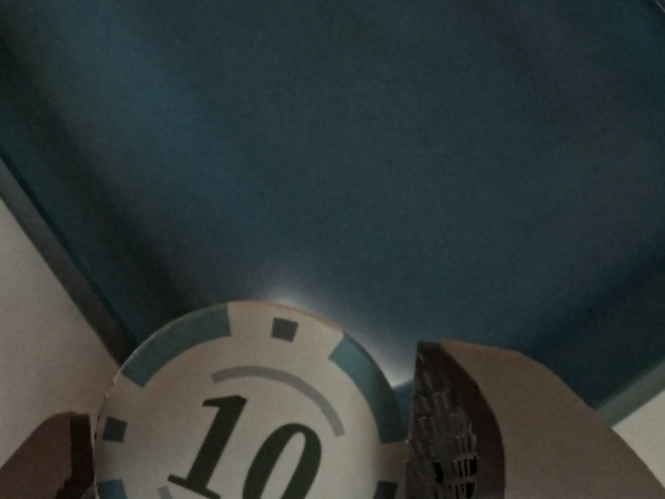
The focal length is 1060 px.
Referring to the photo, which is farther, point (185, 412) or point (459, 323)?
point (459, 323)

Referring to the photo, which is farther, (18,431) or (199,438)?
(18,431)

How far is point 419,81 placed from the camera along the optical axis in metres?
0.247

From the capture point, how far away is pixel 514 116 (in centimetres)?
24.7

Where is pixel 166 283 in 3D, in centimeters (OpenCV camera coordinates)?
(-3.7, 0.7, 23.2)

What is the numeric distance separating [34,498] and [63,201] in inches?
3.58

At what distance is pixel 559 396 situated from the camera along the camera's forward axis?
10.3cm

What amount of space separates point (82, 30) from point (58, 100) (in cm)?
1.8

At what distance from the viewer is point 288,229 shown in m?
0.239

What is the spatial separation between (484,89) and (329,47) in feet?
0.121

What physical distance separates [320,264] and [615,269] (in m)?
0.065

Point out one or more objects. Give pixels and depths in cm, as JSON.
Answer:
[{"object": "white poker chip", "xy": [220, 407], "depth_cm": 13.6}]

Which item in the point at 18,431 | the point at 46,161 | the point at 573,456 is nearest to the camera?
the point at 573,456

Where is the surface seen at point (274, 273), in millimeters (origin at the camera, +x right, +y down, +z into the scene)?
(-13, 5, 237)

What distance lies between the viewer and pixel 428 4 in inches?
9.86

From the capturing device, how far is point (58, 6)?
0.244m

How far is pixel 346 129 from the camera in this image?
0.800ft

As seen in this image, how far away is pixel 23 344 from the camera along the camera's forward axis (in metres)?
0.233
